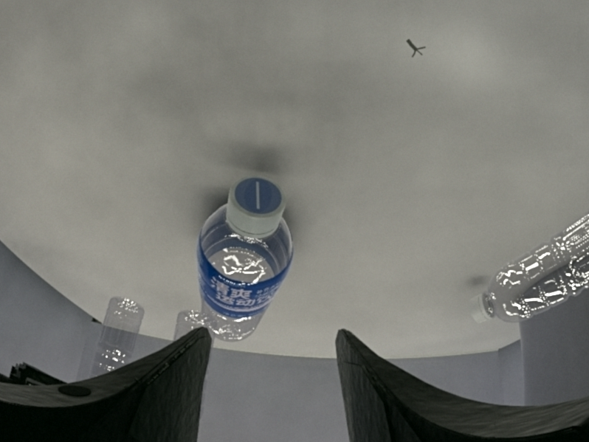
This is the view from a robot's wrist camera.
**Question:** Are the camera and the clear plastic bottle seen at 229,316 separated by more than 52 centimeters? Answer yes or no.
**Answer:** No.

**Question:** Depth reading at the surface at 163,111 in centimetres? Just the number.
**Answer:** 14.5

**Question:** Seen from the camera, which is farther off, the surface at 155,14 or the surface at 69,131?
**Answer:** surface at 69,131

**Question:** Which is nearer in depth, the surface at 420,312 or the surface at 62,139?
**Answer:** surface at 62,139

